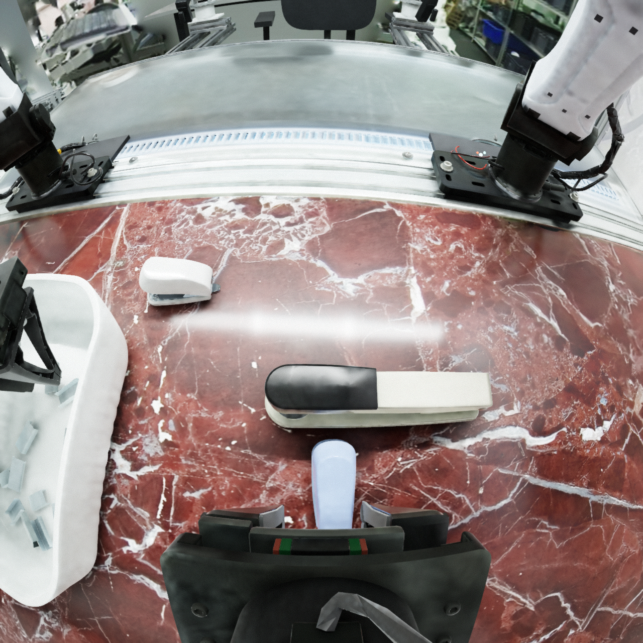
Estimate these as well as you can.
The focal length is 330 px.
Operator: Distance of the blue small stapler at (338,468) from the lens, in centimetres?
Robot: approx. 17.1cm
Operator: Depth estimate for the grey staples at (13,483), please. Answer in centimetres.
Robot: approx. 17.0cm
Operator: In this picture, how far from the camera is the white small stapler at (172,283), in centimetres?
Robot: approx. 23.3cm
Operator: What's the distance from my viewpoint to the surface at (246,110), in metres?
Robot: approx. 0.397m
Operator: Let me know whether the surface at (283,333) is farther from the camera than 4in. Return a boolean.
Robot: true
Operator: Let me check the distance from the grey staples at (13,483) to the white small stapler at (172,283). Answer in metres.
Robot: approx. 0.237m
